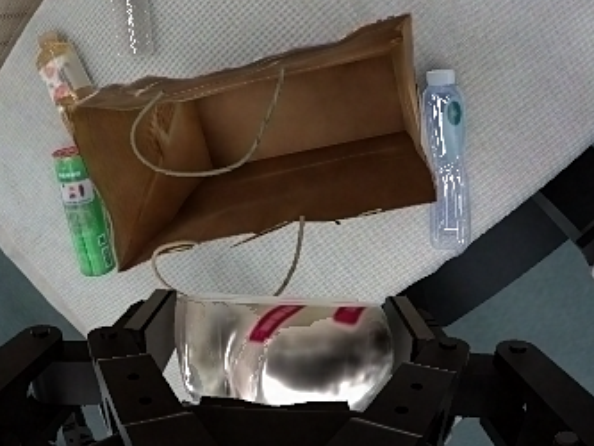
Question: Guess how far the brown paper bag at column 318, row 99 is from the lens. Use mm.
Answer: roughly 534 millimeters

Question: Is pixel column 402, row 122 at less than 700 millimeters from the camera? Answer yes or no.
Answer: yes

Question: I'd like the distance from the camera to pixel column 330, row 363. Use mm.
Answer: roughly 130 millimeters

